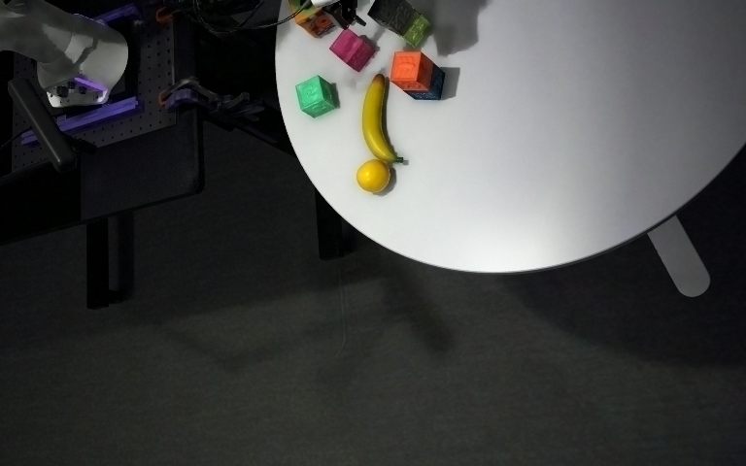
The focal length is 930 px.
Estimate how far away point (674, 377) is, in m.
2.117
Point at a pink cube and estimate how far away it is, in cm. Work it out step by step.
Pixel: (350, 48)
Opposite edges: (337, 37), (367, 62)
Size in pixels = √((367 - 337)² + (62 - 37)²) = 39 px
Physical size ≈ 7.4 cm
Depth = focal length × physical size / size in pixels = 930 × 7.4 / 39 = 176.5 cm
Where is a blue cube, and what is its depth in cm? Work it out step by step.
Pixel: (433, 87)
Opposite edges: (416, 99), (445, 73)
Size in pixels = √((445 - 416)² + (99 - 73)²) = 39 px
Physical size ≈ 7.1 cm
Depth = focal length × physical size / size in pixels = 930 × 7.1 / 39 = 169.3 cm
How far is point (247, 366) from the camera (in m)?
2.669
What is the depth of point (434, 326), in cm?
242.0
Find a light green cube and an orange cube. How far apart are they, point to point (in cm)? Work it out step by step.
Light green cube: pixel (417, 27), depth ≈ 172.1 cm
Orange cube: pixel (420, 68), depth ≈ 162.8 cm
Difference across the image ≈ 9.2 cm
Depth difference = 172.1 - 162.8 = 9.3 cm
Total distance = √(difference across the image² + depth difference²) = √(9.2² + 9.3²) = 13.1 cm
